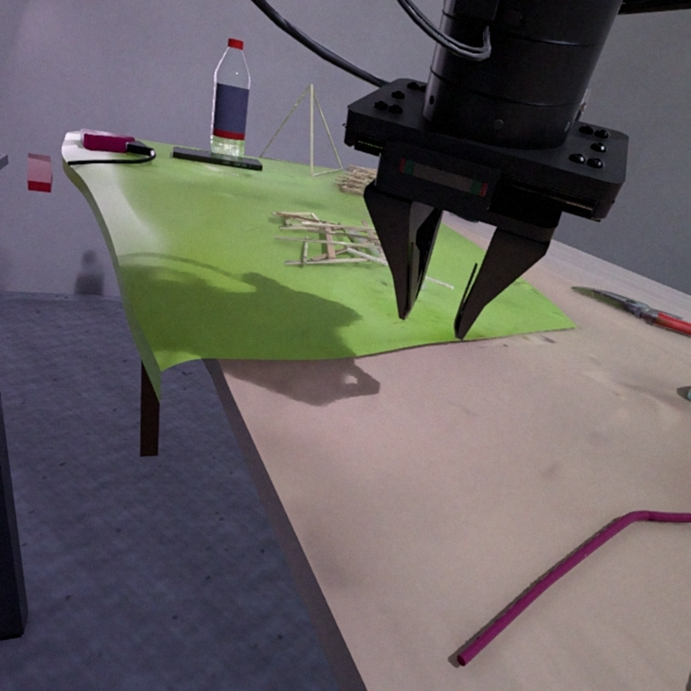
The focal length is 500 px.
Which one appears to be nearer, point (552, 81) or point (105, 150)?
point (552, 81)

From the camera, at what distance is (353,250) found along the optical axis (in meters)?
0.52

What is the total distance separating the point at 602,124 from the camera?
1.46 m

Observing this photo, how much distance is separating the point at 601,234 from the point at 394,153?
148.5 cm

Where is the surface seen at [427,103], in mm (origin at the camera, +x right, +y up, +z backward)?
(31, 91, -189)

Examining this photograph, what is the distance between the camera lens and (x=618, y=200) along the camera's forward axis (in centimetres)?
141.0

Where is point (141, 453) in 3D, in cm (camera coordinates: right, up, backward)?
(-53.6, -28.3, -132.7)

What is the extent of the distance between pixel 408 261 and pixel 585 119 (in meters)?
1.61

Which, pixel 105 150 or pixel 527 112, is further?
pixel 105 150

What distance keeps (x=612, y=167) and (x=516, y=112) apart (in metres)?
0.04

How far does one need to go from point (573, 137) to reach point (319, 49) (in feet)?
0.50

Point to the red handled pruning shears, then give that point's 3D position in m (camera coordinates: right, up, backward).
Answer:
[674,323], at (0.340, 0.023, -0.521)

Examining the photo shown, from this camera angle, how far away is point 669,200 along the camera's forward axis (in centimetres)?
127.2

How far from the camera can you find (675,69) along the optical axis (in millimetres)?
1264

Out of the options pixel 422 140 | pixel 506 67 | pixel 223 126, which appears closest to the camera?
pixel 506 67

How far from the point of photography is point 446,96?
0.584 ft

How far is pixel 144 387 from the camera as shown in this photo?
4.075 ft

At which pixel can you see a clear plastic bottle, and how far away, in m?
[234,110], 0.994 m

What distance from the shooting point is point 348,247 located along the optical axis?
522 mm

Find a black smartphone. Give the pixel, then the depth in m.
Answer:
[236,160], 0.951 m
